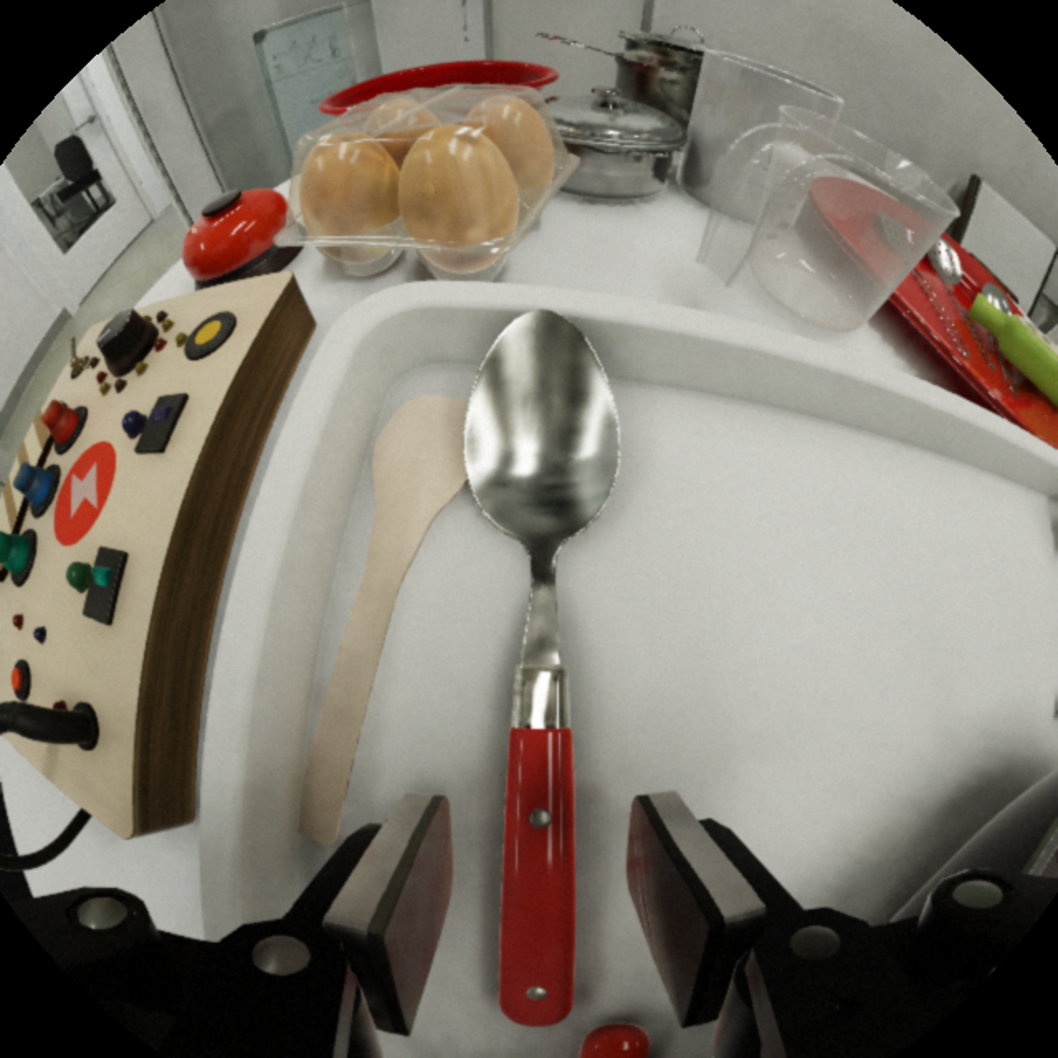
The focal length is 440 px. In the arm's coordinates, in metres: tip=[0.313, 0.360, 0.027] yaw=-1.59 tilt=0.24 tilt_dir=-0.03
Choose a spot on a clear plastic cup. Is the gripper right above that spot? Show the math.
Clear plastic cup: pixel (802, 214)
Spot straight below the gripper: (539, 812)
Offset right in the picture ≈ 0.100 m
Offset up in the picture ≈ 0.176 m
Picture right, in the arm's axes = (cos(yaw), sin(yaw)) = (cos(-1.59), sin(-1.59)) = (-0.019, -1.000)
Picture up, in the arm's axes = (-sin(yaw), cos(yaw)) = (1.000, -0.019)
Move = offset right × picture right + offset up × picture up = 0.100 × (-0.019, -1.000) + 0.176 × (1.000, -0.019) = (0.174, -0.103) m
Target = tip + move = (0.313, 0.360) + (0.174, -0.103) = (0.487, 0.257) m
Length of the move = √(0.174² + (-0.103)²) = 0.202 m
Lined up (within 0.02 m)? 0.202 ≥ 0.02, so no
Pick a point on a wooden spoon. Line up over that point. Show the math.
Wooden spoon: pixel (412, 437)
Spot straight below the gripper: (539, 812)
Offset right in the picture ≈ -0.036 m
Offset up in the picture ≈ 0.096 m
Picture right, in the arm's axes = (cos(yaw), sin(yaw)) = (cos(-1.59), sin(-1.59)) = (-0.019, -1.000)
Picture up, in the arm's axes = (-sin(yaw), cos(yaw)) = (1.000, -0.019)
Move = offset right × picture right + offset up × picture up = -0.036 × (-0.019, -1.000) + 0.096 × (1.000, -0.019) = (0.097, 0.034) m
Target = tip + move = (0.313, 0.360) + (0.097, 0.034) = (0.410, 0.394) m
Length of the move = √(0.097² + 0.034²) = 0.103 m
Already lined up (within 0.02 m)? 0.103 ≥ 0.02, so no
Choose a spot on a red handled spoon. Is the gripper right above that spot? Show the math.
Red handled spoon: pixel (557, 417)
Spot straight below the gripper: (539, 812)
Offset right in the picture ≈ 0.006 m
Offset up in the picture ≈ 0.098 m
Picture right, in the arm's axes = (cos(yaw), sin(yaw)) = (cos(-1.59), sin(-1.59)) = (-0.019, -1.000)
Picture up, in the arm's axes = (-sin(yaw), cos(yaw)) = (1.000, -0.019)
Move = offset right × picture right + offset up × picture up = 0.006 × (-0.019, -1.000) + 0.098 × (1.000, -0.019) = (0.098, -0.008) m
Target = tip + move = (0.313, 0.360) + (0.098, -0.008) = (0.411, 0.352) m
Length of the move = √(0.098² + (-0.008)²) = 0.098 m
Lined up (within 0.02 m)? 0.098 ≥ 0.02, so no
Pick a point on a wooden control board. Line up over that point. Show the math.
Wooden control board: pixel (179, 437)
Spot straight below the gripper: (539, 812)
Offset right in the picture ≈ -0.108 m
Offset up in the picture ≈ 0.090 m
Picture right, in the arm's axes = (cos(yaw), sin(yaw)) = (cos(-1.59), sin(-1.59)) = (-0.019, -1.000)
Picture up, in the arm's axes = (-sin(yaw), cos(yaw)) = (1.000, -0.019)
Move = offset right × picture right + offset up × picture up = -0.108 × (-0.019, -1.000) + 0.090 × (1.000, -0.019) = (0.092, 0.106) m
Target = tip + move = (0.313, 0.360) + (0.092, 0.106) = (0.405, 0.466) m
Length of the move = √(0.092² + 0.106²) = 0.140 m
Already lined up (within 0.02 m)? 0.140 ≥ 0.02, so no
